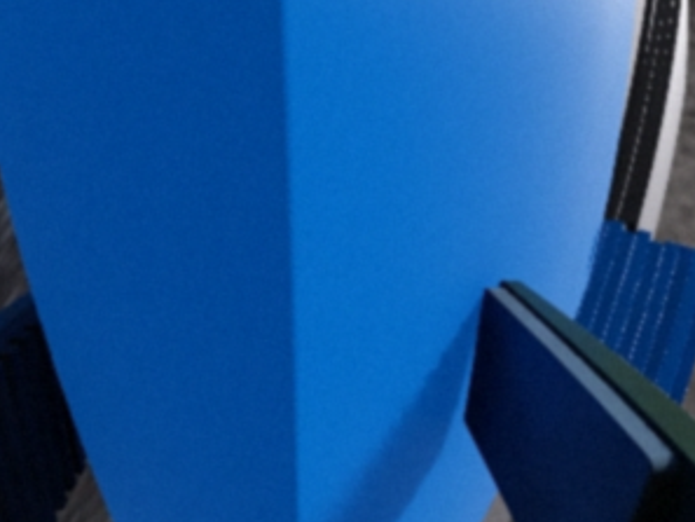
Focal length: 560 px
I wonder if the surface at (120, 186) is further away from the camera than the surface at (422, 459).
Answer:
no
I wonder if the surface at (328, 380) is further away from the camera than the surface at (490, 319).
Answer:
no
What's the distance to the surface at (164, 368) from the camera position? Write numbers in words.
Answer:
five centimetres
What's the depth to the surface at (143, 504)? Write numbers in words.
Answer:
six centimetres
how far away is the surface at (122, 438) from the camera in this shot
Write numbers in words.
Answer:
six centimetres
